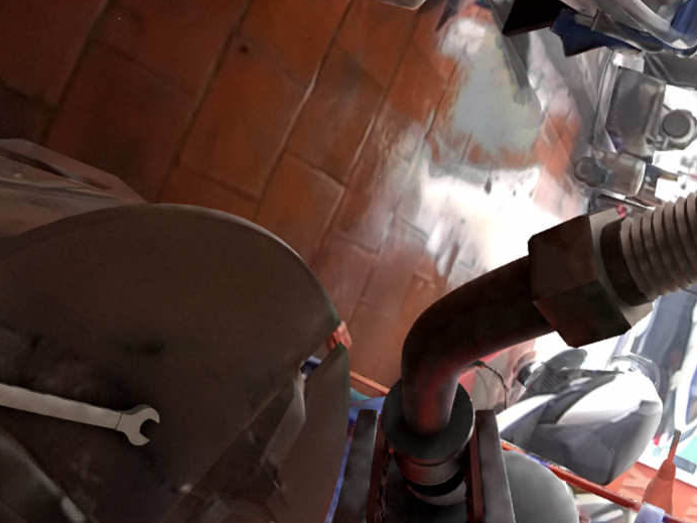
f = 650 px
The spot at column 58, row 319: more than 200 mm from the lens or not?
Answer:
yes
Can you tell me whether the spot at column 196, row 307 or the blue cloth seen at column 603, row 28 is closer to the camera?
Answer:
the spot at column 196, row 307
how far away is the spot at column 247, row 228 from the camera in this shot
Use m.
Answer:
0.431 m
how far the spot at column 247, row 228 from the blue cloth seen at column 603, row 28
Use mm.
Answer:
634 mm
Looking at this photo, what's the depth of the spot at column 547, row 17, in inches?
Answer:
43.4 in
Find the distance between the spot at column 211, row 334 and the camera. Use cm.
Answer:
43.2 cm
